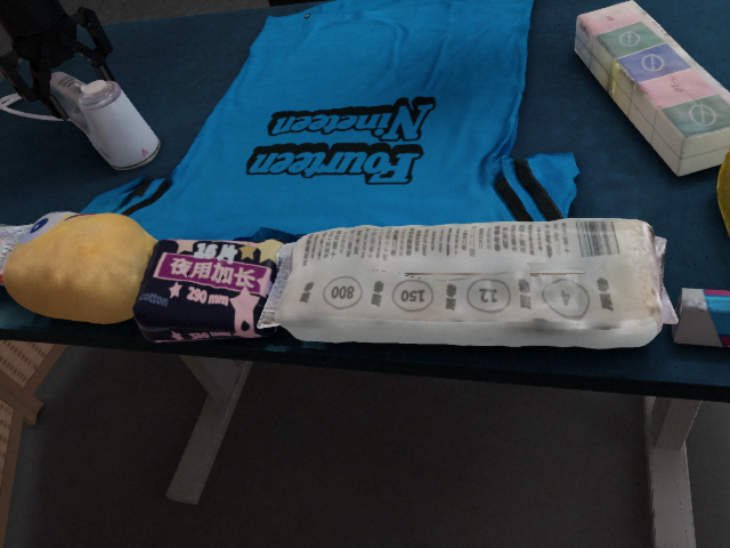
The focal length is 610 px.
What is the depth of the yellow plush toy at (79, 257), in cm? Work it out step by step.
True span ~ 11.2 cm
Endpoints: (59, 318), (94, 213)
Apparent span = sqrt((94 - 59)**2 + (318 - 213)**2) = 111 px
Depth = focal length * true span / apparent span = 610 * 11.2 / 111 = 61.5 cm
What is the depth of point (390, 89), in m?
0.828
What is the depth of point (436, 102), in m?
0.787
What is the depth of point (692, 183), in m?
0.612
